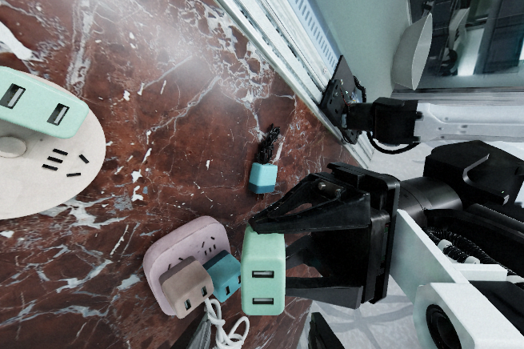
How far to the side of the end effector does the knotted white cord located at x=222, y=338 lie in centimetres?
left: 7 centimetres
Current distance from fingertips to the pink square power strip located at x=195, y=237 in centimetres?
18 centimetres
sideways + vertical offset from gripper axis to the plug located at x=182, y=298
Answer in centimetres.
left: 8 centimetres, then down: 8 centimetres
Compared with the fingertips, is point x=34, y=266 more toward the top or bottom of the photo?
top
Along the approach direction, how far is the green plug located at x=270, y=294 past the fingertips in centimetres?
2 centimetres
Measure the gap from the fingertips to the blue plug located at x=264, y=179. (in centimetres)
23 centimetres
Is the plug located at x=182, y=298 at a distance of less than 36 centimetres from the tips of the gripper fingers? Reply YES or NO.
YES
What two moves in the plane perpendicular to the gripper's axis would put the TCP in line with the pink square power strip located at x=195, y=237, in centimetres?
left: 8 centimetres, then down: 5 centimetres
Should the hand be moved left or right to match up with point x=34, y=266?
left
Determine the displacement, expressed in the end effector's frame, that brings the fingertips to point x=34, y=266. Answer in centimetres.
left: 20 centimetres, then down: 3 centimetres, then forward: 8 centimetres
